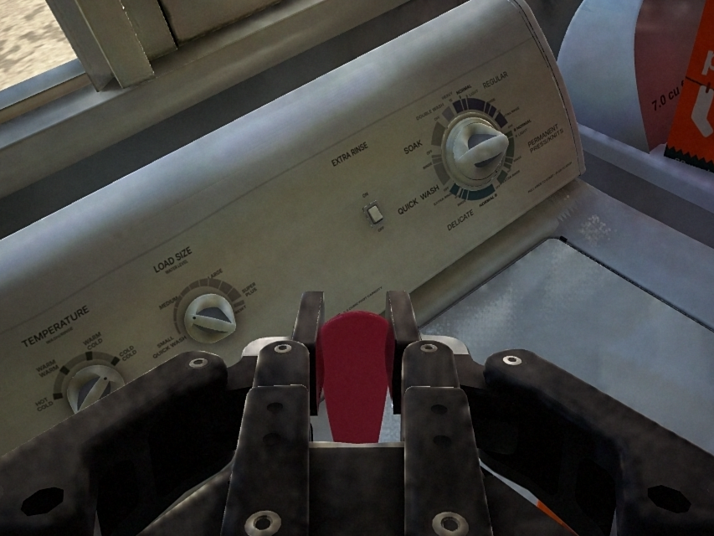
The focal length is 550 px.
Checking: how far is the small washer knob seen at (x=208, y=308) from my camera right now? about 0.429m
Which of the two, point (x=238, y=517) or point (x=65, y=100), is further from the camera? point (x=65, y=100)
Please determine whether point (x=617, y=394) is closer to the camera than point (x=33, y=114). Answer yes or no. yes
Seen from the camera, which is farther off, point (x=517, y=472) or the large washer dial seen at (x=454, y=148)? the large washer dial seen at (x=454, y=148)
